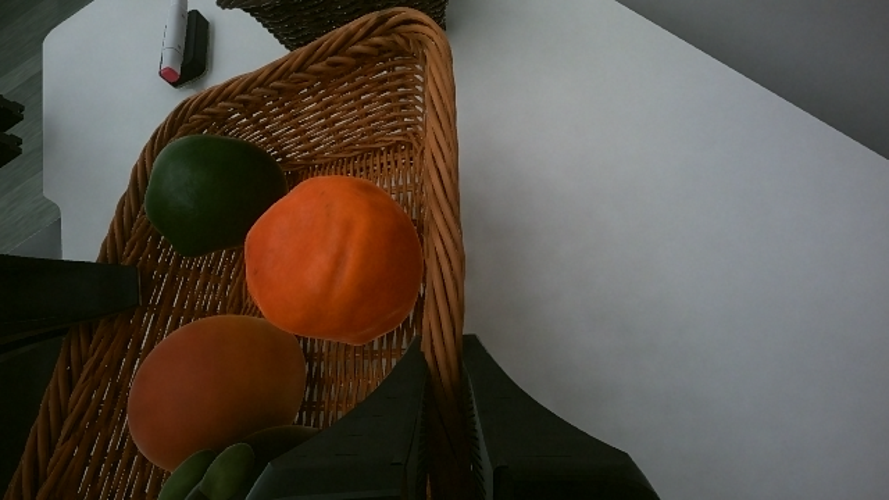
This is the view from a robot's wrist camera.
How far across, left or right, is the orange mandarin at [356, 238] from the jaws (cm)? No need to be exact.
3 centimetres to the left.

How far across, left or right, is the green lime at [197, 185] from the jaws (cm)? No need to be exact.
12 centimetres to the left.

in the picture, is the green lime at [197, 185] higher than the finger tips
Yes.

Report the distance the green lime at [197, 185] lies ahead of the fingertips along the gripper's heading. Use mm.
About 62 millimetres.

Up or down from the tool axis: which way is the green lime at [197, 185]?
Up.

